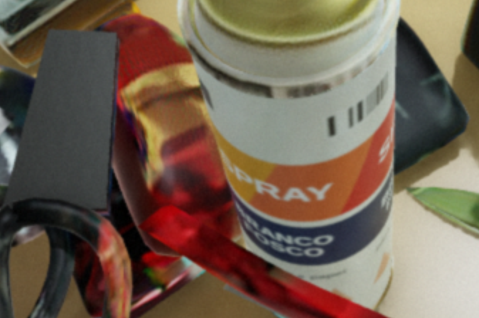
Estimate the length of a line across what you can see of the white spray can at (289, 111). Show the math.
True span ≈ 5.6 cm
Edge pixels: (207, 109), (394, 114)
Span in the image = √((394 - 207)² + (114 - 109)²) = 187 px
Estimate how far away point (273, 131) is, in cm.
24.9
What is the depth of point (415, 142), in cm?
40.3
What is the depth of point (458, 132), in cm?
40.7
